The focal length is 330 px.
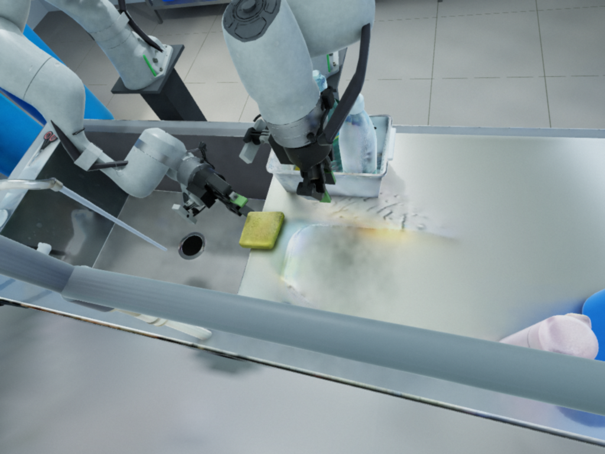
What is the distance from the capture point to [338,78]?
95.1cm

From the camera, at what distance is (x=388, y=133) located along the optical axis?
27.77 inches

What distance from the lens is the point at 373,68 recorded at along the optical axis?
2246mm

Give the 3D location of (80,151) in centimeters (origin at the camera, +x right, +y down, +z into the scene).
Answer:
(-50.2, -17.0, 74.1)

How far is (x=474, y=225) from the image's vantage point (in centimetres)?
69.2

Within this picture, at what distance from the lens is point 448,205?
72.4 centimetres

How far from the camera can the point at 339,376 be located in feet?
1.55

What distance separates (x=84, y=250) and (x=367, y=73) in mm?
1973

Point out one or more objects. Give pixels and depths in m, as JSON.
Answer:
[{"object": "yellow sponge", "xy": [268, 226], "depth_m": 0.769}]

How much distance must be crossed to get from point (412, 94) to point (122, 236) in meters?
1.83

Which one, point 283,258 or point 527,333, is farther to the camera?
point 283,258

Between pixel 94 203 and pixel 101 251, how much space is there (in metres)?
0.20

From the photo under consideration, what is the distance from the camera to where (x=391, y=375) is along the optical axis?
1.542 ft

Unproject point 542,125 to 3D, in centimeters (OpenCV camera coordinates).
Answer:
(130.5, -55.0, 178.3)

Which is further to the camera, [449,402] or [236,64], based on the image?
[449,402]

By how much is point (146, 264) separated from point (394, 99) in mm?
1736

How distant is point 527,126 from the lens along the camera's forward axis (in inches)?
70.89

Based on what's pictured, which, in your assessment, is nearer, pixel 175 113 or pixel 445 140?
pixel 445 140
